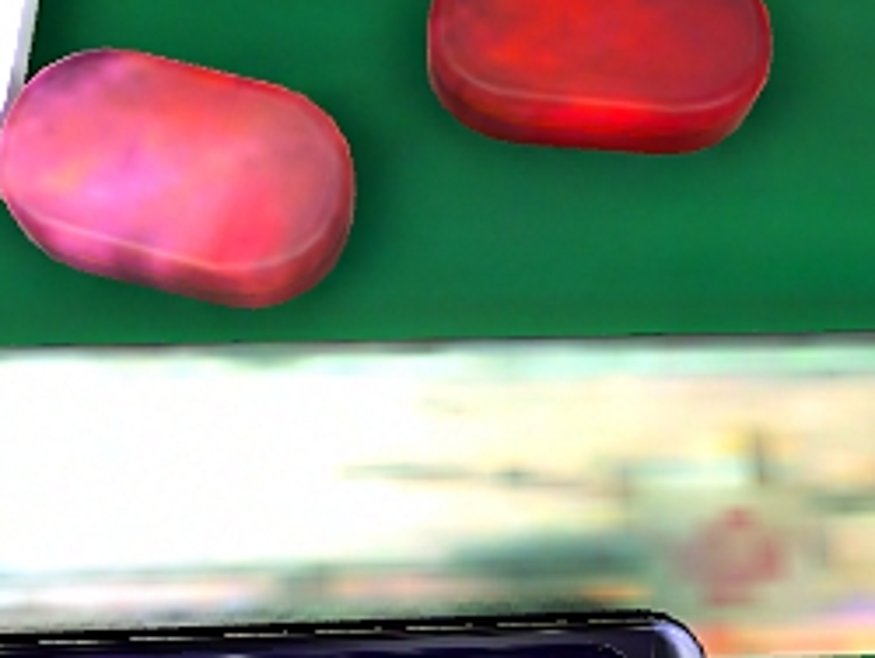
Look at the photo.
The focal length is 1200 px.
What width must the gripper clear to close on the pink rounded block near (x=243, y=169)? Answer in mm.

37

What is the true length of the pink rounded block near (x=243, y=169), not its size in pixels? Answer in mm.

58

